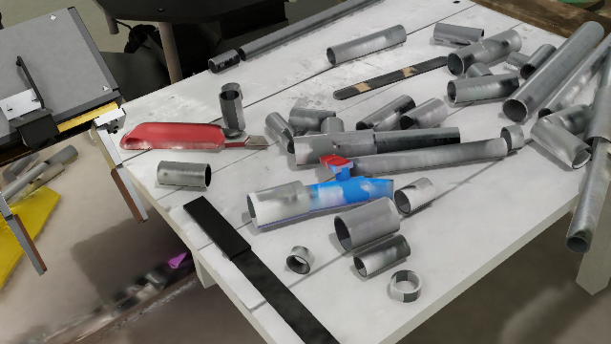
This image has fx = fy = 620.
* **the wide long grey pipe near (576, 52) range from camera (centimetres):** 79
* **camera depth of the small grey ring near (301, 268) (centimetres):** 57
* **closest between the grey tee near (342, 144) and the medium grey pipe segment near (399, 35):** grey tee
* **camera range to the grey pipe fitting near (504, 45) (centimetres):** 82
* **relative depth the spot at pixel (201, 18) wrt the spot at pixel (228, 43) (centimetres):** -21
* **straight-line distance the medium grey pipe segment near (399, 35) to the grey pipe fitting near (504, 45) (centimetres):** 14
